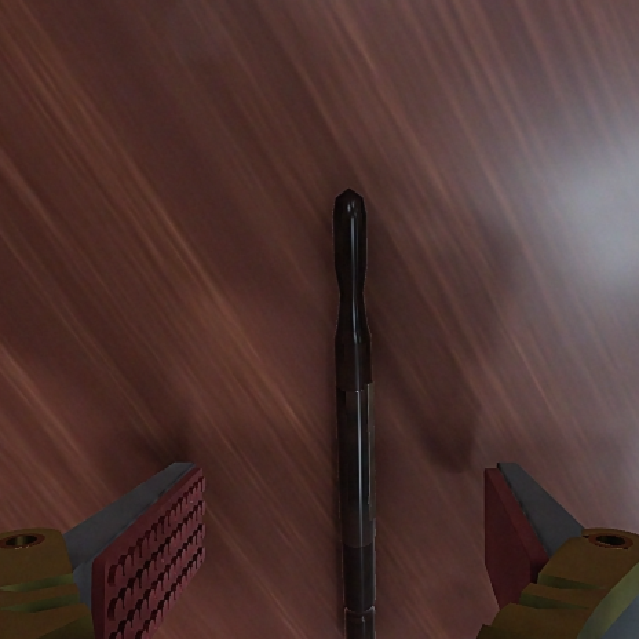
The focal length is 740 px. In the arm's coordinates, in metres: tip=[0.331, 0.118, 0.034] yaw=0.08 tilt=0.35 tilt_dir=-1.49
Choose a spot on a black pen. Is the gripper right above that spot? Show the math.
Black pen: at (353, 435)
Where the gripper would land: (349, 480)
Gap right in the image: about 0.002 m
Gap up in the image: about 0.013 m
Image right, in the arm's axes = (cos(yaw), sin(yaw)) = (cos(0.08), sin(0.08)) = (0.997, 0.080)
Image up, in the arm's axes = (-sin(yaw), cos(yaw)) = (-0.080, 0.997)
Move = gap right * image right + gap up * image up = 0.002 * (0.997, 0.080) + 0.013 * (-0.080, 0.997) = (0.001, 0.013) m
Goal = tip + move = (0.331, 0.118) + (0.001, 0.013) = (0.332, 0.131) m
Distance to move = sqrt(0.001^2 + 0.013^2) = 0.013 m
Lined up (within 0.02 m)? 0.013 < 0.02, so yes
